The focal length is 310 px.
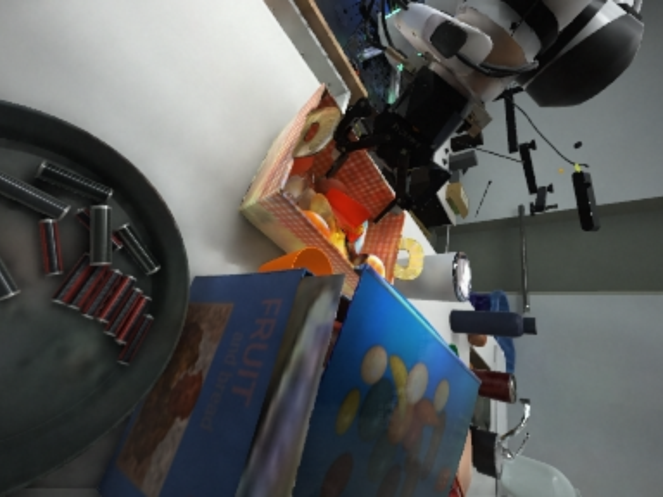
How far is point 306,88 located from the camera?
0.52 metres

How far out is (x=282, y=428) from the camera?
0.523 feet

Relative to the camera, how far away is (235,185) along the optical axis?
0.38m

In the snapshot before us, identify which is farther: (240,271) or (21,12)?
(240,271)

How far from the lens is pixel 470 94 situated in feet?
1.04

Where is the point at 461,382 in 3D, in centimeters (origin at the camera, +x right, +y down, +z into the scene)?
(13.3, 13.9, 33.2)

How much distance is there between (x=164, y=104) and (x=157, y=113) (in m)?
0.01

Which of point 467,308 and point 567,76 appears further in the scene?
point 467,308

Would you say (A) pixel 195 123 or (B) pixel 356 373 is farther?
(A) pixel 195 123

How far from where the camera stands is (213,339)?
247mm

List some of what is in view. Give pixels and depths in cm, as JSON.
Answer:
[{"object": "battery", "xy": [135, 313], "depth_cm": 25.7}, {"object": "navy blue water bottle", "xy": [477, 320], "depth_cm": 94.8}, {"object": "red toy food", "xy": [335, 197], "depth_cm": 43.2}]

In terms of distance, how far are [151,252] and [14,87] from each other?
0.525 ft

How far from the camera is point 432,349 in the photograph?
0.27m

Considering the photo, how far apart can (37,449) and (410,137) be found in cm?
42.7

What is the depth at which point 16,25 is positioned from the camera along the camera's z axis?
0.22 metres

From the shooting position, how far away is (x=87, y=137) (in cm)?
22.0

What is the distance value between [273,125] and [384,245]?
0.26m

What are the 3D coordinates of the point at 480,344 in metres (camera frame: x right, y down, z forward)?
(0.504, 0.329, 1.101)
